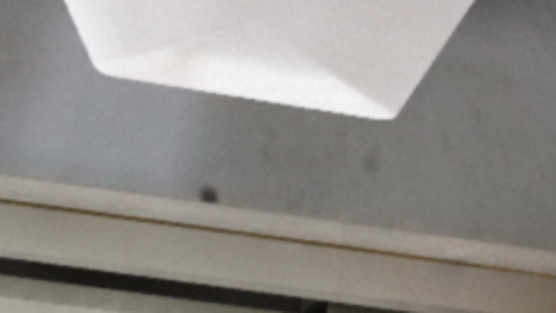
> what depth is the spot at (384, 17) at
It's about 10.6 centimeters away.
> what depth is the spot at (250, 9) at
It's about 11.1 centimeters away.
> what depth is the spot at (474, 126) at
It's about 43.1 centimeters away.
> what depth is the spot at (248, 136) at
It's about 41.3 centimeters away.
